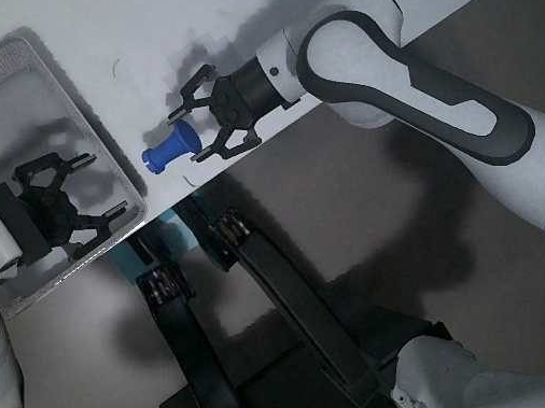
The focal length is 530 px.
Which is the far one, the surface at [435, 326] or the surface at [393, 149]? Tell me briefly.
the surface at [393, 149]
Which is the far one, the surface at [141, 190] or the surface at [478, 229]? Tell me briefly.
the surface at [478, 229]
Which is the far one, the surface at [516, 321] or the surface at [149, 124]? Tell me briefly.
the surface at [516, 321]
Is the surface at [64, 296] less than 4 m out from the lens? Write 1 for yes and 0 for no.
1
